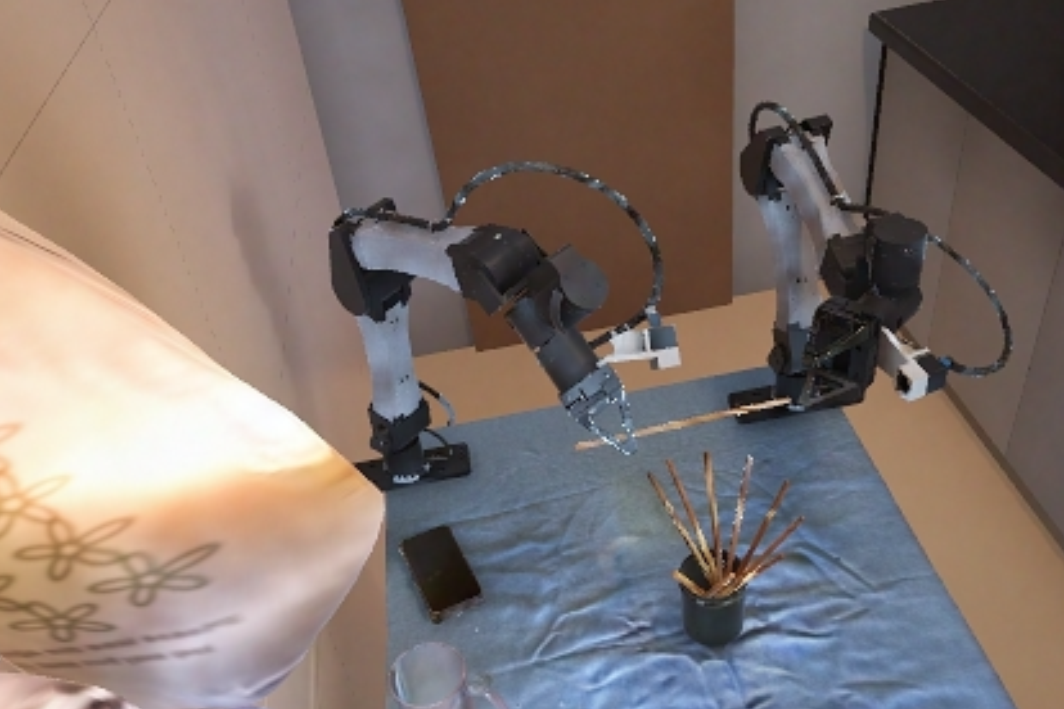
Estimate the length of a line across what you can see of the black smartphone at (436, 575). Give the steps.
Actual size ≈ 7.8 cm
Opposite edges: (416, 585), (467, 561)
Apparent size = sqrt((467 - 416)^2 + (585 - 561)^2) = 56 px
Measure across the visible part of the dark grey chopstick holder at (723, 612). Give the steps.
Actual size ≈ 7.7 cm
Opposite edges: (681, 615), (745, 615)
Apparent size = 745 - 681 = 64 px
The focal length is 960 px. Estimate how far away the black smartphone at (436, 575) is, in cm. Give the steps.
Distance = focal length * actual size / apparent size = 960 * 7.8 / 56 = 133.7 cm
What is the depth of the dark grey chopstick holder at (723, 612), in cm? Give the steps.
Distance = focal length * actual size / apparent size = 960 * 7.7 / 64 = 115.5 cm
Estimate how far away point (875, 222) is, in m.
1.08
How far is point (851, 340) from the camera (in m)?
1.03
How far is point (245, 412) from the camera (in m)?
0.57
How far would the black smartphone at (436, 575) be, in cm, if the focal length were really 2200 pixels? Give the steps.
Distance = focal length * actual size / apparent size = 2200 * 7.8 / 56 = 306.4 cm
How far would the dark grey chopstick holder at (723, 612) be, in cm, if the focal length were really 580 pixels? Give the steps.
Distance = focal length * actual size / apparent size = 580 * 7.7 / 64 = 69.8 cm
